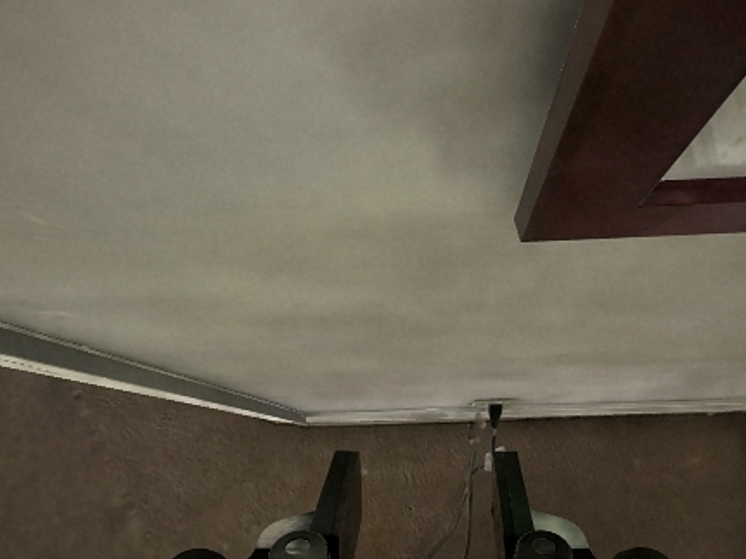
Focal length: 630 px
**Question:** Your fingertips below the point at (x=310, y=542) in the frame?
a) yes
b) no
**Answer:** b) no

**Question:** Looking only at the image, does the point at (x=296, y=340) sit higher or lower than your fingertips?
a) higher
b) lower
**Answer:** a) higher

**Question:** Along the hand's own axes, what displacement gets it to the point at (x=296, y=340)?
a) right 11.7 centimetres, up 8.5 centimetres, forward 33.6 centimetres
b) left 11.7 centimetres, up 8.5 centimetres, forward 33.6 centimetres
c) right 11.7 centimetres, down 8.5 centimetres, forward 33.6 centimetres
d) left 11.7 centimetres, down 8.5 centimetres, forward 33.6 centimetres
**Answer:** d) left 11.7 centimetres, down 8.5 centimetres, forward 33.6 centimetres

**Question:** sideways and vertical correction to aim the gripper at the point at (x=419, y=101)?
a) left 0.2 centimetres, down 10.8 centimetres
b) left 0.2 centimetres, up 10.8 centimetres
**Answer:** b) left 0.2 centimetres, up 10.8 centimetres

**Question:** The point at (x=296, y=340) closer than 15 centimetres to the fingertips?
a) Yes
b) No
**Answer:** b) No

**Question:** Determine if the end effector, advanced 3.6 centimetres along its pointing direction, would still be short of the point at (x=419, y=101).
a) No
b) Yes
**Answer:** a) No

